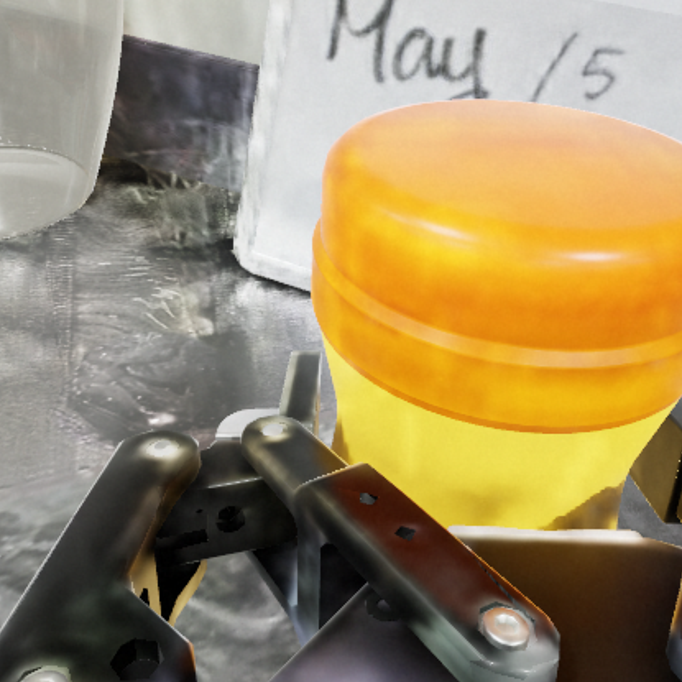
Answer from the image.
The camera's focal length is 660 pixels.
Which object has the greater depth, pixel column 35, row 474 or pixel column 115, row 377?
Pixel column 115, row 377.
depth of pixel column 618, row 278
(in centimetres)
8.8 cm.
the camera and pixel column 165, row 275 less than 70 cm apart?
Yes.
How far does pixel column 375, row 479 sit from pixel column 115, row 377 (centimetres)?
29.8 cm.
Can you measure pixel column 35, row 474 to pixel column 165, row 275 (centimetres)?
17.0 cm.
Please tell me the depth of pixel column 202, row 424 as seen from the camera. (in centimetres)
34.5 cm.
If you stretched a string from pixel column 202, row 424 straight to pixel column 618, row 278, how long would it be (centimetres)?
28.4 cm.
